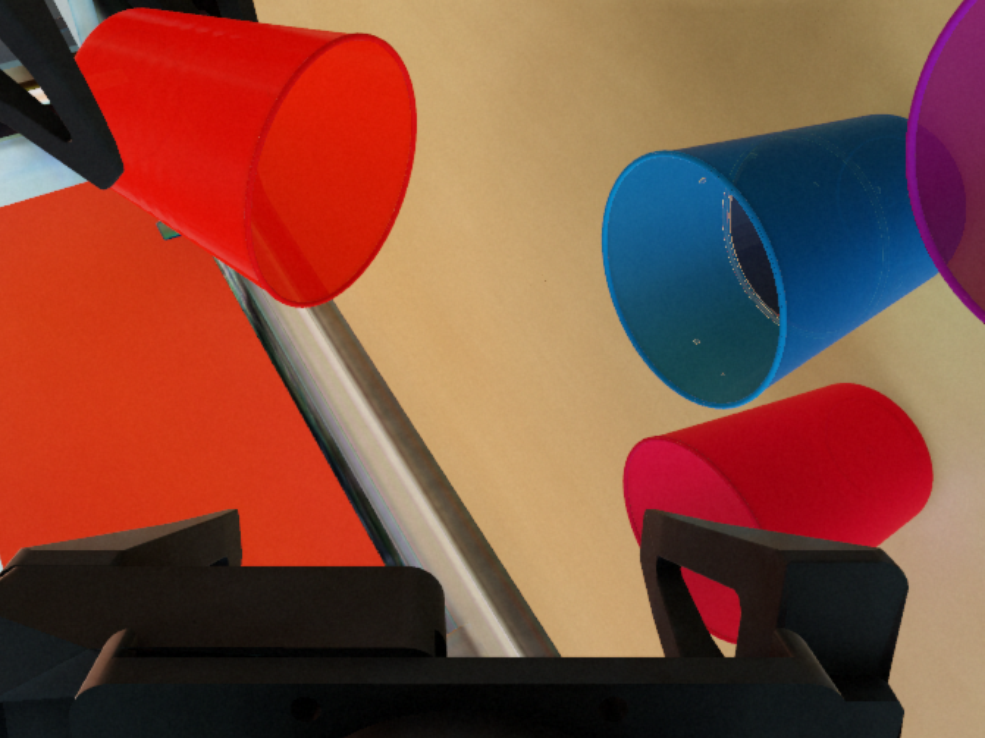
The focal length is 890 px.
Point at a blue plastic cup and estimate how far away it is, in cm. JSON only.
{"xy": [784, 250], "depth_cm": 22.2}
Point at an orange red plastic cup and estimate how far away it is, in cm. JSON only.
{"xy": [325, 131], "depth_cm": 28.7}
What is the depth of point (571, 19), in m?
0.39
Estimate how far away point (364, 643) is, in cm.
12.2
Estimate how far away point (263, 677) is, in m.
0.12
